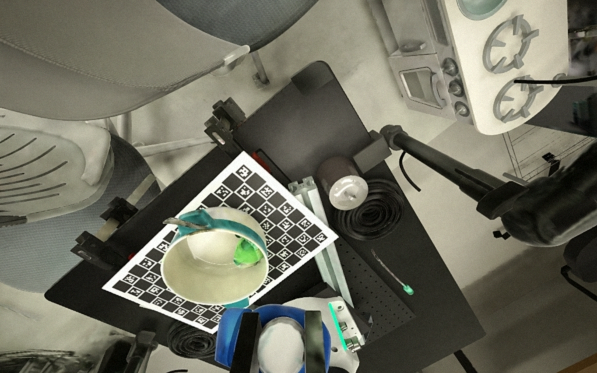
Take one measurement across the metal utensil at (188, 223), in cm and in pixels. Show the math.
True size ~ 4.4 cm
Endpoints: (165, 220), (208, 226)
Size in the image = sqrt((208 - 165)**2 + (226 - 220)**2) = 43 px
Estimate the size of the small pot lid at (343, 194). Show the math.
True size ~ 5.5 cm
Endpoints: (330, 201), (366, 183)
Size in the image = sqrt((366 - 330)**2 + (201 - 183)**2) = 40 px
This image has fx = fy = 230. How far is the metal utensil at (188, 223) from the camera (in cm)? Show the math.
Depth = focal length * true size / size in the image = 230 * 4.4 / 43 = 23.5 cm
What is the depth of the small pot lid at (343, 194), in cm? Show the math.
Depth = focal length * true size / size in the image = 230 * 5.5 / 40 = 31.6 cm
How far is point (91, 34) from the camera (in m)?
0.22
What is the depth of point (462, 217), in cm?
158.3
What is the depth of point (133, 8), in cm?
29.1
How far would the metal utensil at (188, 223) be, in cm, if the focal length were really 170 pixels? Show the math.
Depth = focal length * true size / size in the image = 170 * 4.4 / 43 = 17.4 cm
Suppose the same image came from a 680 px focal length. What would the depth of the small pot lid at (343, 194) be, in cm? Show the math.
Depth = focal length * true size / size in the image = 680 * 5.5 / 40 = 93.5 cm
